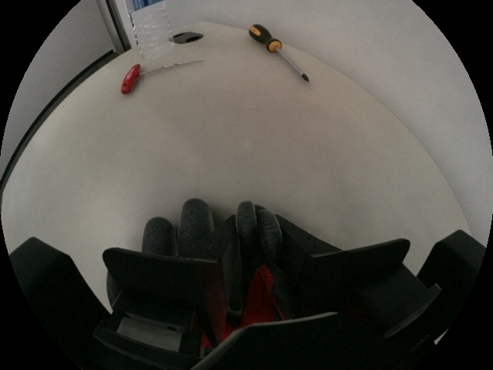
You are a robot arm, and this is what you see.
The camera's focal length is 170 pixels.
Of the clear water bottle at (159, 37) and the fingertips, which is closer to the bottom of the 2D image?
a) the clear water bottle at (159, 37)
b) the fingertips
b
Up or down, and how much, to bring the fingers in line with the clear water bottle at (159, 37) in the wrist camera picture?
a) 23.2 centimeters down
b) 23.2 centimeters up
b
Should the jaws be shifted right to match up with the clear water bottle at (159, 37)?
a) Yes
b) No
b
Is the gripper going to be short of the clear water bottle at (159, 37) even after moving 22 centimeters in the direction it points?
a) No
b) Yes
a
